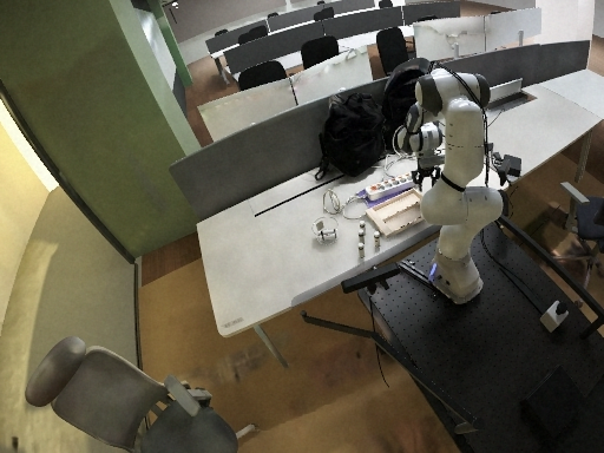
What depth would a depth sensor at the camera report for the grey chair @ (76, 385)? Round it.
The grey chair @ (76, 385) has a depth from the camera of 0.9 meters.
Estimate the real-world distance between the white power strip @ (395, 182) and the wooden tray @ (394, 209). Round it.
The distance separating the white power strip @ (395, 182) and the wooden tray @ (394, 209) is roughly 0.2 meters.
More than 4 meters between the camera and the white power strip @ (395, 182)?
No.
how about the clear plastic container @ (326, 224), is it farther than 2 meters from the camera
No.
What's the depth to the office chair @ (586, 220)? Round it.
Measured from the camera, the office chair @ (586, 220) is 1.3 meters away.
Say which is more distant from the camera: pixel (150, 396) or the black backpack @ (353, 149).
Measured from the camera, the farther of pixel (150, 396) and the black backpack @ (353, 149) is the black backpack @ (353, 149).
